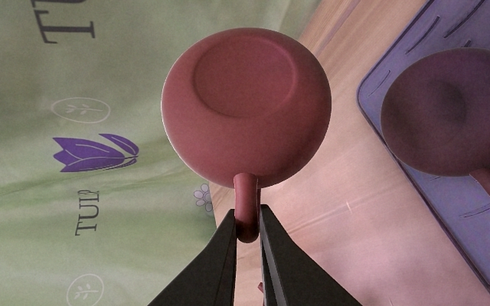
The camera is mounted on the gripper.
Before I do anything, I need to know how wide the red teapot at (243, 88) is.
0.071 meters
